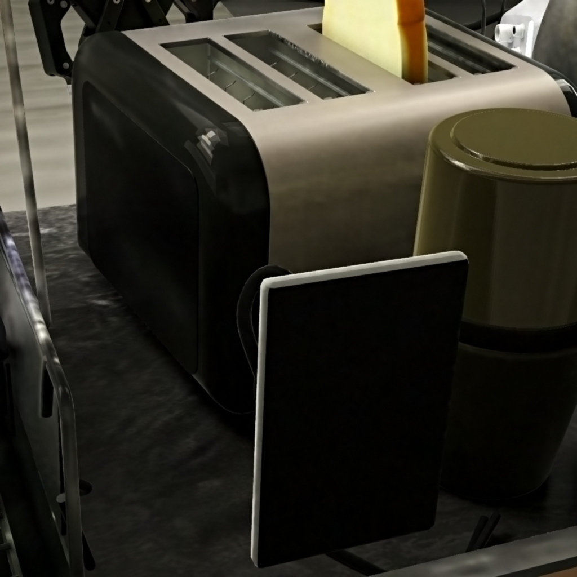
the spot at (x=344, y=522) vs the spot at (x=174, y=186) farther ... The spot at (x=174, y=186).
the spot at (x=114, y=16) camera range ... 88.2 centimetres.
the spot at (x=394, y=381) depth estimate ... 40.3 centimetres.
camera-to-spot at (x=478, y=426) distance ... 64.6 centimetres.
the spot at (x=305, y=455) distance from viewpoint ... 40.4 centimetres.
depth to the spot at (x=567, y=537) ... 50.1 centimetres.
